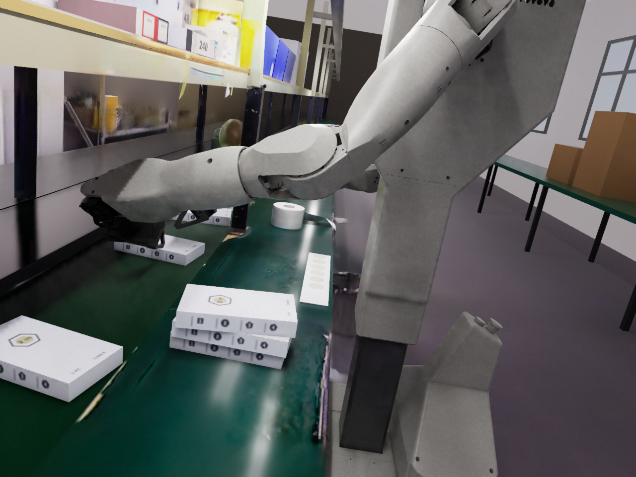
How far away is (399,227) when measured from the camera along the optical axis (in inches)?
43.81

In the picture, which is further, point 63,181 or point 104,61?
point 63,181

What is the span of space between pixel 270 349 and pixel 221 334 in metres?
0.08

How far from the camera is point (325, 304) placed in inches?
41.61

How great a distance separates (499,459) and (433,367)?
750 millimetres

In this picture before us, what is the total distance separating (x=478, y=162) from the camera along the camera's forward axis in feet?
3.49

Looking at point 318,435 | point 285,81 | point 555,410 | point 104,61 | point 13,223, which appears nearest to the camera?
point 104,61

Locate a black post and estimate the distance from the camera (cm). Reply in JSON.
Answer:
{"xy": [250, 120], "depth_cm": 136.8}

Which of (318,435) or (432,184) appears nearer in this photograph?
(318,435)

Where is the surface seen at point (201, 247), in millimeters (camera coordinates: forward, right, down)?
(1232, -301, 22)

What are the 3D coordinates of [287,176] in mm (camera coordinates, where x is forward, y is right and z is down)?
(759, -48, -98)

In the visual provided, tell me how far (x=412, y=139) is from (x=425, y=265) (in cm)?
29.7

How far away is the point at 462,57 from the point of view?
79.8 cm

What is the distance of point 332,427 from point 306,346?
64.0 centimetres

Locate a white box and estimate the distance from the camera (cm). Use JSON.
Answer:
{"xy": [266, 308], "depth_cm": 79.9}

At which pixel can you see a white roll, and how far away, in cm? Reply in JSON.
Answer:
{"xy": [285, 215], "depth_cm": 157.4}

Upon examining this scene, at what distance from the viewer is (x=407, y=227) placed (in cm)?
111.2

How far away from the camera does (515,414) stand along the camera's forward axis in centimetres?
206.0

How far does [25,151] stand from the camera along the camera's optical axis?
1.41 m

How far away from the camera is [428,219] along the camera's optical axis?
110.5 centimetres
